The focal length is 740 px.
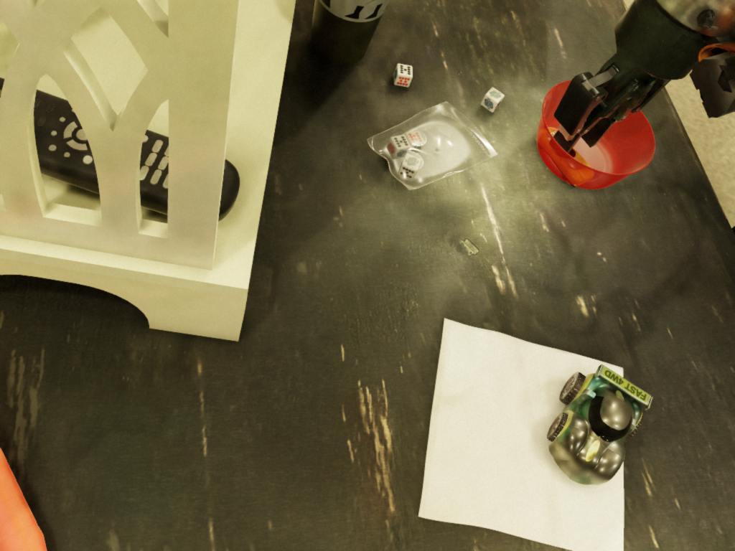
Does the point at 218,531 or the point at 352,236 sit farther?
the point at 352,236

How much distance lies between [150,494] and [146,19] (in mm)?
329

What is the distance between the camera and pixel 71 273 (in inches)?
19.96

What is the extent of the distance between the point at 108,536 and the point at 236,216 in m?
0.23

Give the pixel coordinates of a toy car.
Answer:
[614, 403]

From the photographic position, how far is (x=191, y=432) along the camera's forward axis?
0.54 meters

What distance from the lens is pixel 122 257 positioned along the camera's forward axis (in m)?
0.50

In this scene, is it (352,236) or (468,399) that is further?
(352,236)

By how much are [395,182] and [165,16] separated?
382 millimetres

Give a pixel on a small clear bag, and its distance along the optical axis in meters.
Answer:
(413, 144), 0.700 meters

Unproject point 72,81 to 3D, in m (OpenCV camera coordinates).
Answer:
(-0.143, -0.094, 0.361)

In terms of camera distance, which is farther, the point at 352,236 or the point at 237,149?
the point at 352,236

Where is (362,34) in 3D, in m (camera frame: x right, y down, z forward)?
(-0.005, -0.233, 0.718)

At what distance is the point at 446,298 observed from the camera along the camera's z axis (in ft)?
2.13

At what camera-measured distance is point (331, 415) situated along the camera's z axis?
0.57m

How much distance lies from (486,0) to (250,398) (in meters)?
0.55

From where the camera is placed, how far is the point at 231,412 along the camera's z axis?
21.88 inches

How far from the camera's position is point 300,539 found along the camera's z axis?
523 mm

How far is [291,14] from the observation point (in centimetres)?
65.0
